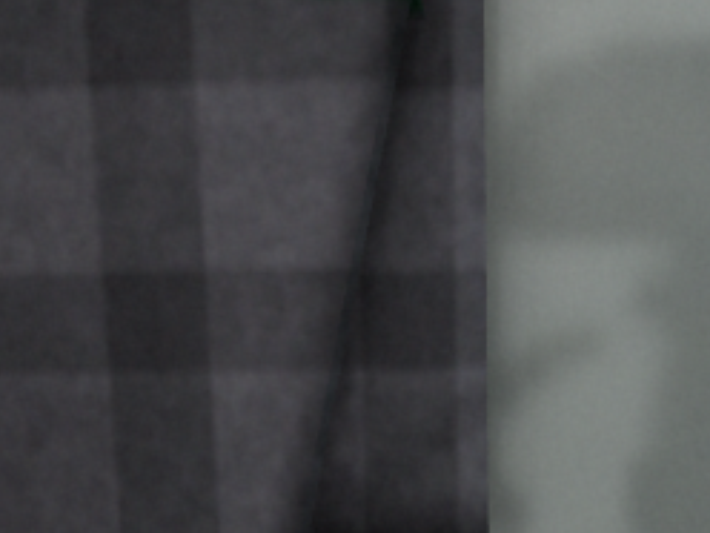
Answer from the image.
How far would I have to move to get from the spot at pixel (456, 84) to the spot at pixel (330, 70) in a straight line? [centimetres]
1.9 centimetres
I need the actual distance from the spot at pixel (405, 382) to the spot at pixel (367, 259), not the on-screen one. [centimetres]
1.8 centimetres
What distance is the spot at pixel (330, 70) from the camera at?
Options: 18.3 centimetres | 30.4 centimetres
18.3 centimetres
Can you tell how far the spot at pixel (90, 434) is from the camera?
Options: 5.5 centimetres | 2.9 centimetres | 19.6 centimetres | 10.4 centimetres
19.6 centimetres
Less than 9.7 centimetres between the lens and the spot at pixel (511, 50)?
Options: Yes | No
No
